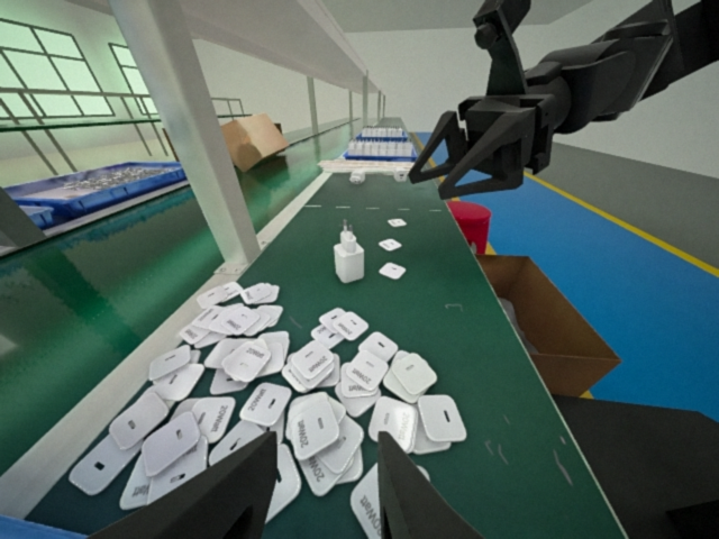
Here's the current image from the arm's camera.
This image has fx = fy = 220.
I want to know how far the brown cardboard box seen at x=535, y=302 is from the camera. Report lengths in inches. 35.4
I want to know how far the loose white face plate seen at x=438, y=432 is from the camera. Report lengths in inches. 6.4
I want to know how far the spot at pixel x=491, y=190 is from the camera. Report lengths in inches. 8.7
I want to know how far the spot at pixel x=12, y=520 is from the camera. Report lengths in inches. 4.4
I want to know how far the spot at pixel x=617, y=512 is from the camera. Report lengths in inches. 18.6
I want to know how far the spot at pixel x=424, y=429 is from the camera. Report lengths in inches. 6.4
